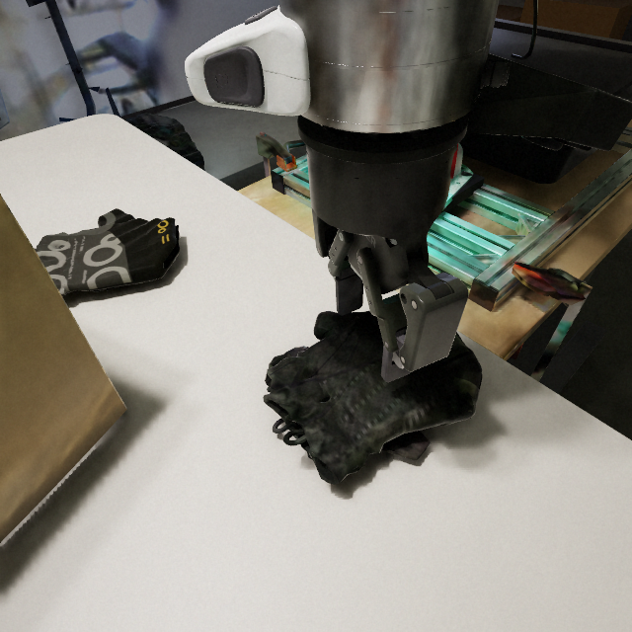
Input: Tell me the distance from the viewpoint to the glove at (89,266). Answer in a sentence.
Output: The camera is separated from the glove at (89,266) by 46.8 cm.
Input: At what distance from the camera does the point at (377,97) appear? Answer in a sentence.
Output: Relative to the camera, the point at (377,97) sits at a depth of 16.2 cm.
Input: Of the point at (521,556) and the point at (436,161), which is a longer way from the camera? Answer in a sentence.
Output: Between the point at (521,556) and the point at (436,161), the more distant from the lens is the point at (521,556).
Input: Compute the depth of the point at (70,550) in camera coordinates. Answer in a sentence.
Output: From where the picture was taken, the point at (70,550) is about 29.1 cm away.
